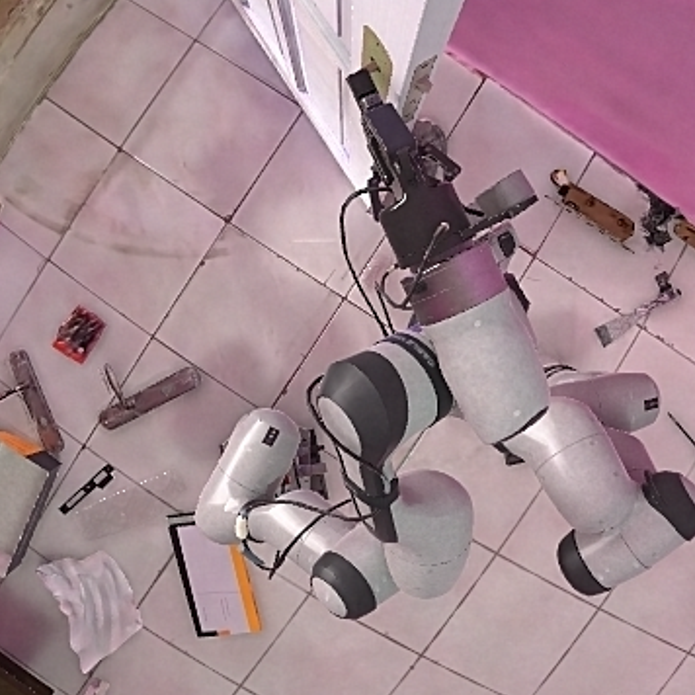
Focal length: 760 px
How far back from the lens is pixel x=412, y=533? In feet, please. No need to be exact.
3
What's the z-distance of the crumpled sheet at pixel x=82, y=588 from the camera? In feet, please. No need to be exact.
5
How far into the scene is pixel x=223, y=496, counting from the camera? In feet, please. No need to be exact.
4
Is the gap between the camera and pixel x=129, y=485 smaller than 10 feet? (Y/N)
Y.
